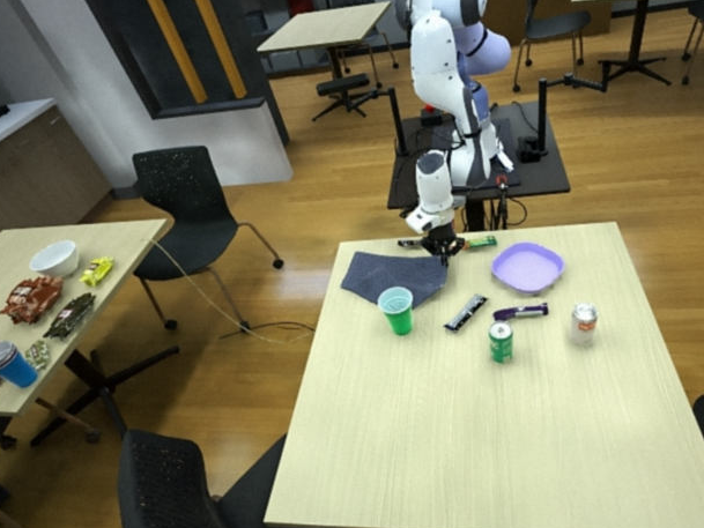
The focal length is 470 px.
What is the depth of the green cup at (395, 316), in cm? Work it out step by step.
True span: about 12.7 cm
Edge pixels: (395, 287), (395, 333)
Span in pixels = 333 - 287 = 46 px
Depth = focal length * true span / span in pixels = 470 * 12.7 / 46 = 129.8 cm
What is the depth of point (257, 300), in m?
2.56
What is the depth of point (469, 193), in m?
1.53
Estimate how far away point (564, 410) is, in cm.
104.4
